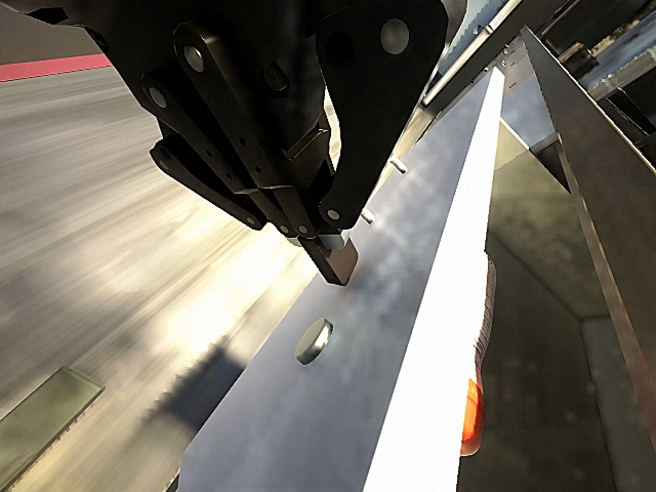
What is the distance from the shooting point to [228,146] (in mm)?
77

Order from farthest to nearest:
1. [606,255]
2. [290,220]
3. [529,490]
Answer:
[529,490] > [606,255] > [290,220]

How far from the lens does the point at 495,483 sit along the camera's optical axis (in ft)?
0.690

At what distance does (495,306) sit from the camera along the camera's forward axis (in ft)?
1.076

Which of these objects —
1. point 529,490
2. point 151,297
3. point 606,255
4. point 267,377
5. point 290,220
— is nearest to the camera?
point 290,220

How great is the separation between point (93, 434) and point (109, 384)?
100mm

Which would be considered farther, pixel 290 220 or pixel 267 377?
pixel 267 377

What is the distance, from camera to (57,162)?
0.725m

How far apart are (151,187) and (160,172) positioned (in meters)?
0.074

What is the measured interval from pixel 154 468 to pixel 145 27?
868mm

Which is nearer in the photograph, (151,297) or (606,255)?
(606,255)

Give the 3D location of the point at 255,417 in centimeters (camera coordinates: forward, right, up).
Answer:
(9.2, -2.9, -6.9)

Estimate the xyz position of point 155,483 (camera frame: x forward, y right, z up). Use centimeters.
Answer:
(55.0, -41.6, -57.2)

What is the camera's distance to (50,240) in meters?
0.641

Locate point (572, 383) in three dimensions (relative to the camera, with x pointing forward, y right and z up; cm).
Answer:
(33.8, 36.2, -20.4)

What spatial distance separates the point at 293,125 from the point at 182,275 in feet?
2.783

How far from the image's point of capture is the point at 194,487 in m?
0.090

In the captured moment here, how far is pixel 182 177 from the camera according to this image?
0.106 m

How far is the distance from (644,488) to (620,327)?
1.131ft

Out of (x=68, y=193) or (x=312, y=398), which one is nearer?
(x=312, y=398)

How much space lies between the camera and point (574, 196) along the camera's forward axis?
0.758 feet

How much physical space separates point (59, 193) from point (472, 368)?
1090mm

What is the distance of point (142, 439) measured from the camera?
56.9 centimetres
